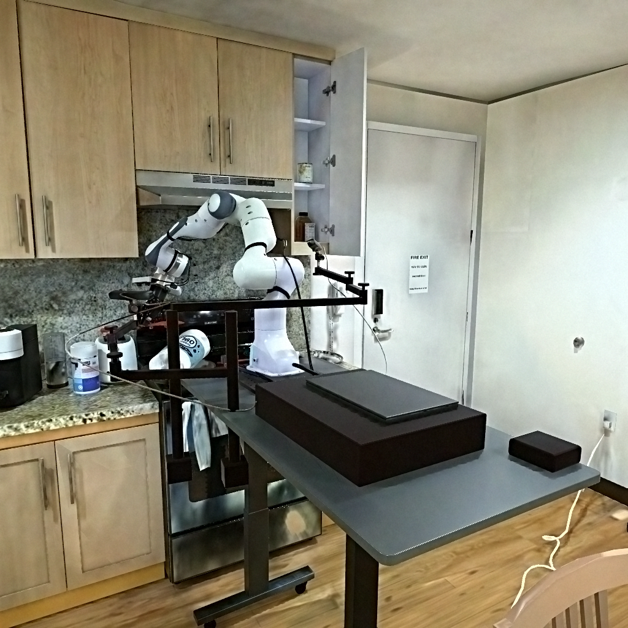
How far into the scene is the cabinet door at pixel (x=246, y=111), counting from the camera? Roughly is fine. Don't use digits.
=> Two hundred thirty-four centimetres.
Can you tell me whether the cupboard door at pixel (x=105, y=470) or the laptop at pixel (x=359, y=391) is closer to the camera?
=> The laptop.
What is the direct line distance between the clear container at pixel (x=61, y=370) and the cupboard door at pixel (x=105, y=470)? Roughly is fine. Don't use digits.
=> Fifty-two centimetres.
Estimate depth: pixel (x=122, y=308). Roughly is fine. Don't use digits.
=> Two hundred forty-seven centimetres.
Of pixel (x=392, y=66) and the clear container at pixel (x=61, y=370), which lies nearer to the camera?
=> The clear container at pixel (x=61, y=370).
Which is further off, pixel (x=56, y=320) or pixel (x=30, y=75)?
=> Pixel (x=56, y=320).
